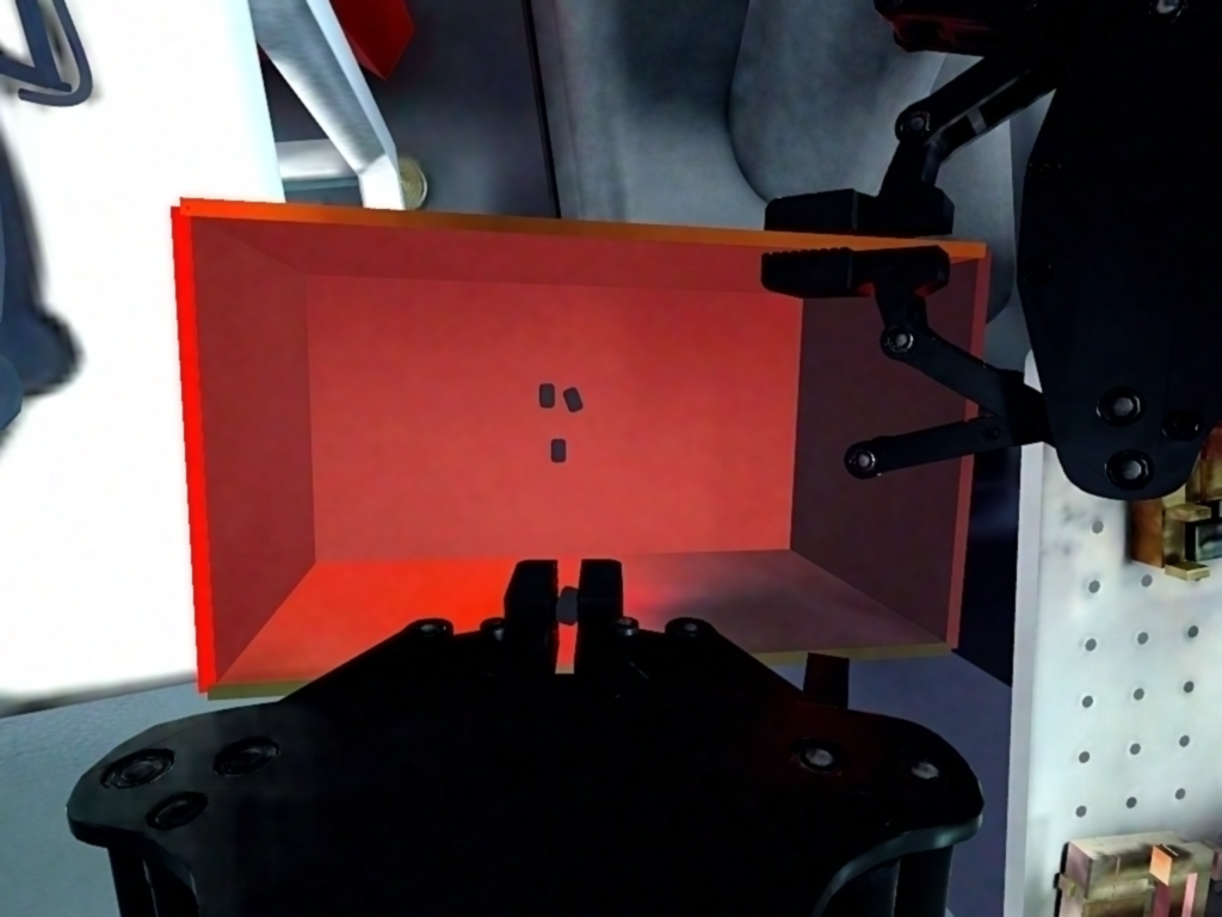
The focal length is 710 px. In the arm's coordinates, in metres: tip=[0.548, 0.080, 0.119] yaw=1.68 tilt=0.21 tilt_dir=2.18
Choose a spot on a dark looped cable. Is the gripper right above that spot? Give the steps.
Dark looped cable: pixel (16, 71)
Spot straight below the gripper: (537, 512)
Gap right in the image ~ -0.155 m
Gap up in the image ~ 0.136 m
Image right, in the arm's axes = (cos(yaw), sin(yaw)) = (cos(1.68), sin(1.68)) = (-0.109, 0.994)
Image up, in the arm's axes = (-sin(yaw), cos(yaw)) = (-0.994, -0.109)
Move = gap right * image right + gap up * image up = -0.155 * (-0.109, 0.994) + 0.136 * (-0.994, -0.109) = (-0.118, -0.169) m
New position = tip + move = (0.548, 0.080) + (-0.118, -0.169) = (0.430, -0.089) m
Distance to move = sqrt((-0.118)**2 + (-0.169)**2) = 0.206 m
Lined up (within 0.02 m)? 0.206 >= 0.02, so no
